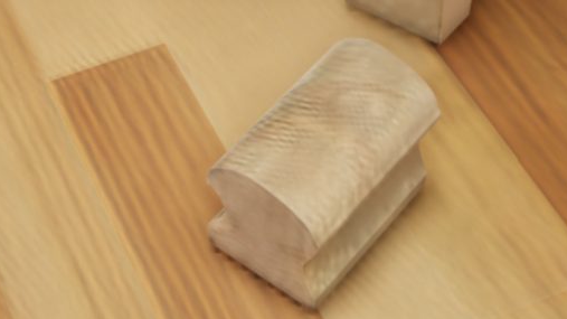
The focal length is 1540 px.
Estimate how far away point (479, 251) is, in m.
0.34
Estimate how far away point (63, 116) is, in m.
0.38
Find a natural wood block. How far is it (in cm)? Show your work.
Position in the image: (328, 180)
Endpoints: (241, 263), (412, 68)
Apparent span = sqrt((412 - 241)^2 + (263 - 68)^2) = 259 px
Real span ≈ 5.7 cm
Depth = focal length * real span / apparent span = 1540 * 5.7 / 259 = 33.9 cm
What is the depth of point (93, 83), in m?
0.38
